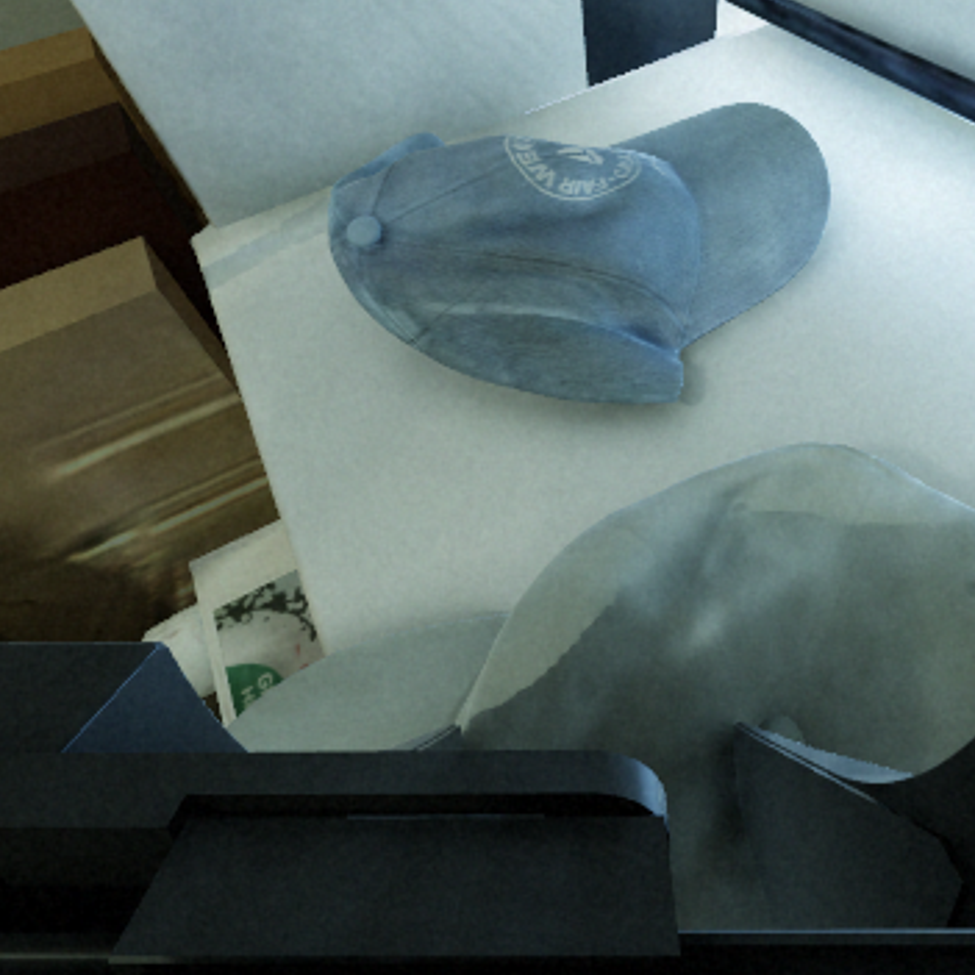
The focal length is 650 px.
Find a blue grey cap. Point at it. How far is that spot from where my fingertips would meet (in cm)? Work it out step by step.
Where the fingertips would meet: at (591, 739), depth ~ 15.4 cm
Blue grey cap: at (656, 212), depth ~ 29.4 cm
Forward = object depth - fingertip depth = 29.4 - 15.4 = 14.0 cm
Right of the fingertips ~ 3.3 cm
Down from the fingertips ~ -17.4 cm
Distance = sqrt(forward**2 + right**2 + down**2) = sqrt(14.0**2 + 3.3**2 + (-17.4)**2) = 22.6 cm
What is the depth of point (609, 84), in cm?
46.1
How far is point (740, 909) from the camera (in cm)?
13.2
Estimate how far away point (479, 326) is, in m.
0.26
